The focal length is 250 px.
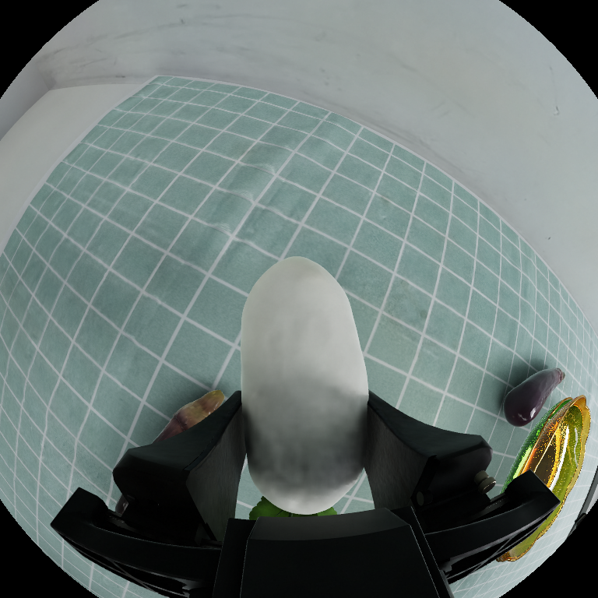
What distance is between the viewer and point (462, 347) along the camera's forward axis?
0.20m

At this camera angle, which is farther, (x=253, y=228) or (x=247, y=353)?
(x=253, y=228)

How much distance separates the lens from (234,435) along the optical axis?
3.27 inches

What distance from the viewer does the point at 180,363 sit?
17.2 cm

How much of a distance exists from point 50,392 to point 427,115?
512 millimetres

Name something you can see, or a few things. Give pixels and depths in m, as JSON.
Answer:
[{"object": "white radish", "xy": [304, 400], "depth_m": 0.081}]

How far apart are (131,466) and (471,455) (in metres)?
0.08

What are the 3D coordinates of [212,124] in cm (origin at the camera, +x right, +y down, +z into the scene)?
(-10.5, -21.3, 23.7)

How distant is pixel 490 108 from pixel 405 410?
333mm

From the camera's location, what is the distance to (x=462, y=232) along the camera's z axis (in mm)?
241

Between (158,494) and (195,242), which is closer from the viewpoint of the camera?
(158,494)

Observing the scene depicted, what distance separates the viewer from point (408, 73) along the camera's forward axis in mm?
177

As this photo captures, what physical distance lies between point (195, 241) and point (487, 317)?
307mm

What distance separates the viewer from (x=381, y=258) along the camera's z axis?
215 millimetres

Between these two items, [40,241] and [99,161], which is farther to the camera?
[99,161]

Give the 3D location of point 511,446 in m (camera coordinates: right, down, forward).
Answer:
(0.259, 0.180, 0.184)

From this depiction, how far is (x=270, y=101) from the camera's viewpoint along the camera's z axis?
0.842 ft

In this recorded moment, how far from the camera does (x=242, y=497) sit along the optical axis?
15.0 centimetres
